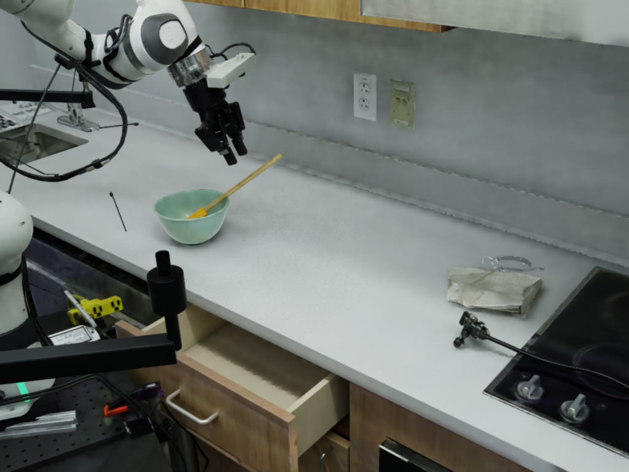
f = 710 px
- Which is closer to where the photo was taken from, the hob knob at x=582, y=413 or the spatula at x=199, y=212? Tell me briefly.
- The hob knob.
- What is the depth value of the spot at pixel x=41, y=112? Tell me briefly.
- 2.49 m or so.
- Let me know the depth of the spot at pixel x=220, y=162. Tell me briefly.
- Depth: 2.03 m.
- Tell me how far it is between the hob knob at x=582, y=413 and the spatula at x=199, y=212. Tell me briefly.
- Close to 0.90 m.
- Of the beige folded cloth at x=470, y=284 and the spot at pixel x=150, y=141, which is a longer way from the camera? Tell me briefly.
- My answer is the spot at pixel x=150, y=141.
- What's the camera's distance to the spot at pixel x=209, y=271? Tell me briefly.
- Maybe 1.48 m.
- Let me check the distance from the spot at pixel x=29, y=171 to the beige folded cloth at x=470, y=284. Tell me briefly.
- About 1.31 m apart.
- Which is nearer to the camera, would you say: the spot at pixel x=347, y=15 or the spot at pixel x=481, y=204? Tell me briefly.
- The spot at pixel x=347, y=15 is the nearer one.
